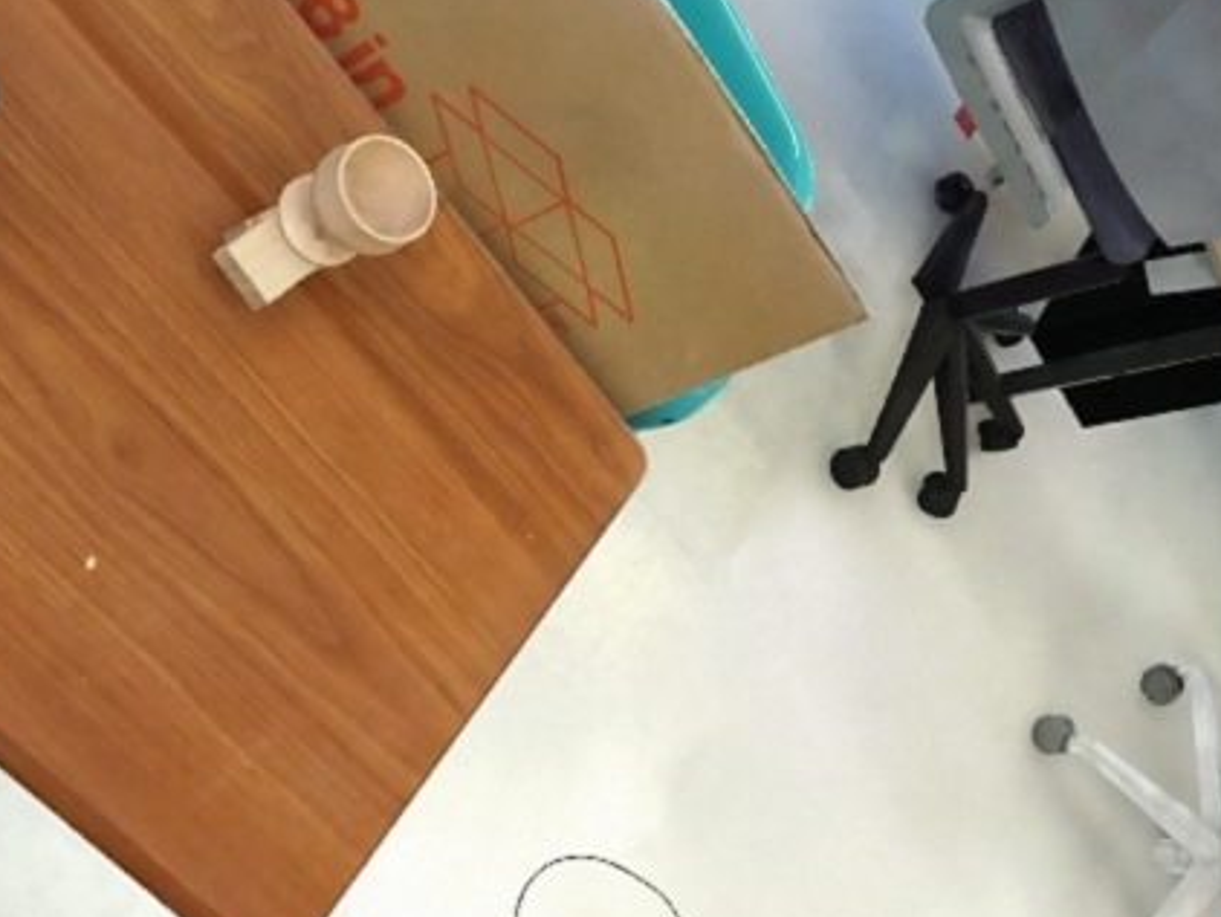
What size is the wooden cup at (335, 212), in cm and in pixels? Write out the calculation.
True span ≈ 7.1 cm
Edge pixels: (283, 239), (427, 168)
Apparent span = sqrt((427 - 283)^2 + (239 - 168)^2) = 161 px
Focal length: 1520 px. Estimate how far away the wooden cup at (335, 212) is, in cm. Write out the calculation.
Distance = focal length * true span / apparent span = 1520 * 7.1 / 161 = 67.0 cm
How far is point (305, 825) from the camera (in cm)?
69.5
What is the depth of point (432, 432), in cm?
77.5
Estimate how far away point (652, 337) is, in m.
0.844
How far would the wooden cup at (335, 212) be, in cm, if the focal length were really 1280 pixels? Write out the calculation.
Distance = focal length * true span / apparent span = 1280 * 7.1 / 161 = 56.4 cm
